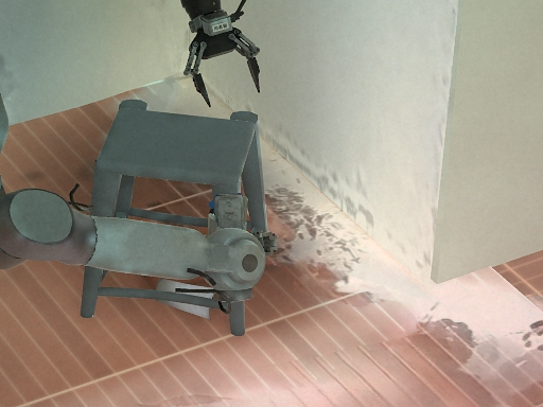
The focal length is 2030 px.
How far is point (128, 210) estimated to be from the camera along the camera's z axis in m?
3.620

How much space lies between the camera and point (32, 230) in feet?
8.881

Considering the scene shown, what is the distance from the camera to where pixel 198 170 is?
3282 millimetres

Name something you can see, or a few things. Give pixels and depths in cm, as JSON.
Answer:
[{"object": "blue-grey stool", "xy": [220, 166], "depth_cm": 329.1}]

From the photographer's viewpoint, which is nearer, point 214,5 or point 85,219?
point 85,219

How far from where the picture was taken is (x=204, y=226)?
3.603m

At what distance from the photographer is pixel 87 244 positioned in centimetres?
278.8

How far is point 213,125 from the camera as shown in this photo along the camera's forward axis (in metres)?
3.396

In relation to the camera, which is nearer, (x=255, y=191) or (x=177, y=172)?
(x=177, y=172)

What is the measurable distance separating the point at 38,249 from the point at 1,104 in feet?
0.706

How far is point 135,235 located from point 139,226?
15mm

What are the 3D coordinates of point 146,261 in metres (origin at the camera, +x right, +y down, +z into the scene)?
(-0.173, 0.080, 2.830)

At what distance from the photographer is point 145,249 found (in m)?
2.828

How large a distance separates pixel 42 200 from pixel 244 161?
25.59 inches

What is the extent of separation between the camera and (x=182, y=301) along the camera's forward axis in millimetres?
3412

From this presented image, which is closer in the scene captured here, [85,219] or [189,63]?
[85,219]

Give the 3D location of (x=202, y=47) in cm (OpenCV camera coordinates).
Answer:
(-11.9, -26.7, 346.8)

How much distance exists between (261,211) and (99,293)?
337mm
